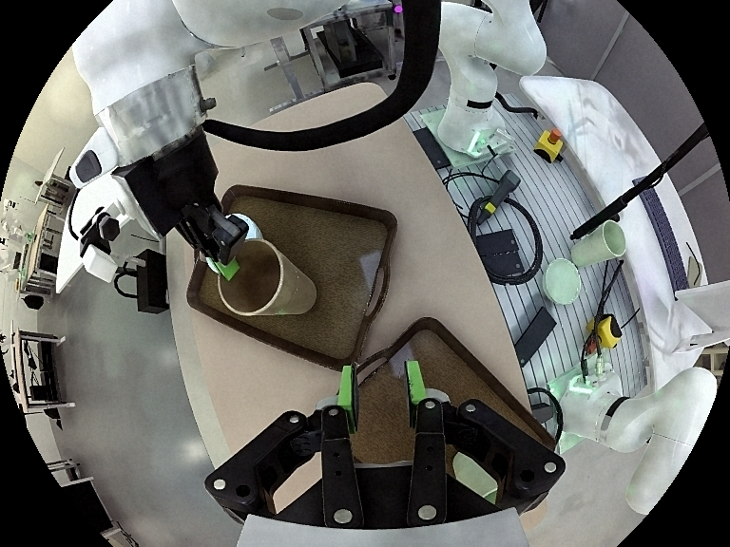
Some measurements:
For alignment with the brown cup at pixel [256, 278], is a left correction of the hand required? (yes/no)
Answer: yes
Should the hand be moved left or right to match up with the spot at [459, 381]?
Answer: right
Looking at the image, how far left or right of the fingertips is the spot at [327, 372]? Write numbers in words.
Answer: eight centimetres to the left
